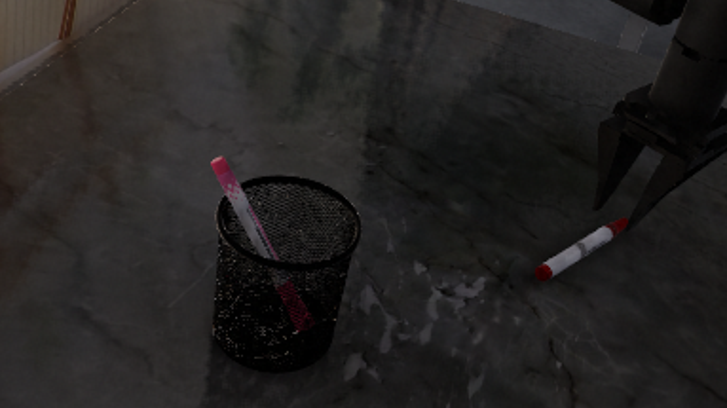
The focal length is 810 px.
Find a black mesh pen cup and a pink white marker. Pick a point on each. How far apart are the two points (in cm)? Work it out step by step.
Black mesh pen cup: at (242, 342), depth ≈ 53.6 cm
Pink white marker: at (243, 209), depth ≈ 49.5 cm
Gap in the image plane ≈ 8.8 cm
Depth gap = 53.6 - 49.5 = 4.1 cm
Total distance = sqrt(gap in the image plane^2 + depth gap^2) = sqrt(8.8^2 + 4.1^2) = 9.7 cm
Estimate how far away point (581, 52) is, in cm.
106.3
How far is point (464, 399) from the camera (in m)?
0.544
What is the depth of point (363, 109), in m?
0.821
